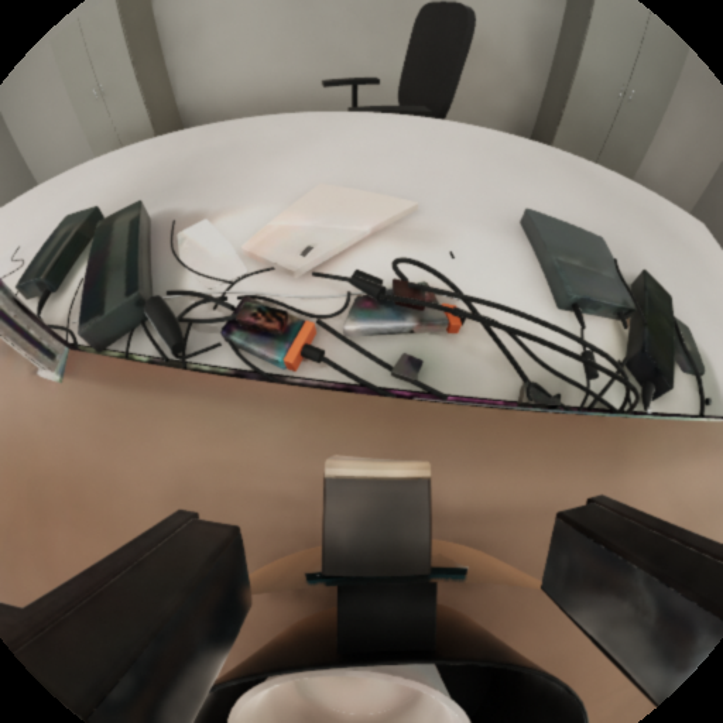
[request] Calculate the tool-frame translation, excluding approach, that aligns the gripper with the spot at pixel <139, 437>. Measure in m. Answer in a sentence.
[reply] The in-plane displacement from the gripper axis to the spot at pixel <139, 437> amounts to 0.217 metres to the left and 0.017 metres down.
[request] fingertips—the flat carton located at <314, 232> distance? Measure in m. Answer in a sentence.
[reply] The separation between the fingertips and the flat carton located at <314, 232> measures 0.366 metres.
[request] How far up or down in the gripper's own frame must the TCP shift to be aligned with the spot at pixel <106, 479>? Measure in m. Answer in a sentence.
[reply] The TCP, moving up or down in the end effector's frame to center on the spot at pixel <106, 479>, needs to go 0.060 metres down.
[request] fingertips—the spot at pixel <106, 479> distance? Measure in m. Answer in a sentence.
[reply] The separation between the fingertips and the spot at pixel <106, 479> measures 0.305 metres.
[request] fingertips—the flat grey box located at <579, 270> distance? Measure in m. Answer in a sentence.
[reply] The separation between the fingertips and the flat grey box located at <579, 270> measures 0.404 metres.
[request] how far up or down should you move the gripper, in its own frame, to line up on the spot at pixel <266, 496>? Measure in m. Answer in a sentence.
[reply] The TCP, moving up or down in the tool frame to center on the spot at pixel <266, 496>, needs to go 0.051 metres down.
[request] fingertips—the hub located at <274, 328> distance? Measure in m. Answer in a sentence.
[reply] The separation between the fingertips and the hub located at <274, 328> measures 0.241 metres.
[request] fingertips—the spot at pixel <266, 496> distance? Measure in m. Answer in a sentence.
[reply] The separation between the fingertips and the spot at pixel <266, 496> measures 0.193 metres.
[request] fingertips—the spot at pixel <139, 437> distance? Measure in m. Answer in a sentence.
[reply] The separation between the fingertips and the spot at pixel <139, 437> measures 0.283 metres.
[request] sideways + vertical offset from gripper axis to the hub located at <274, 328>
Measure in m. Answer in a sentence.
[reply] The sideways and vertical offset from the gripper's axis to the hub located at <274, 328> is 0.086 metres to the left and 0.086 metres up.
